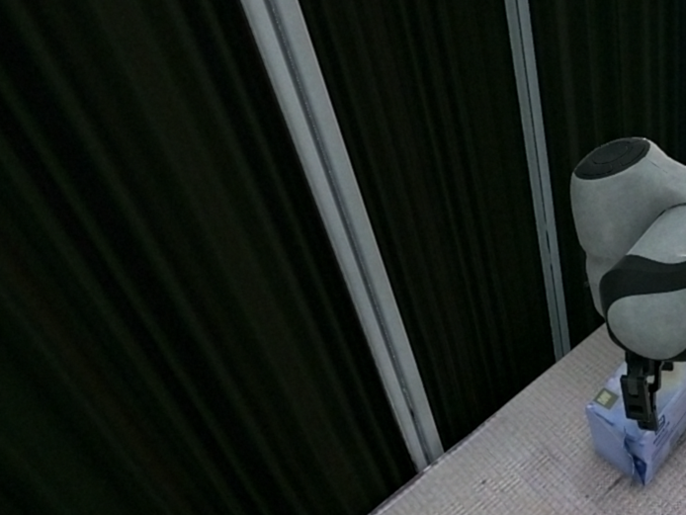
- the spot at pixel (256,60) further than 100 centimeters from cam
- Nope
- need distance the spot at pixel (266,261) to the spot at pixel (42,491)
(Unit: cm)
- 33.9 centimeters
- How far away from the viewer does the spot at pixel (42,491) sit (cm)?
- 75.7 centimeters
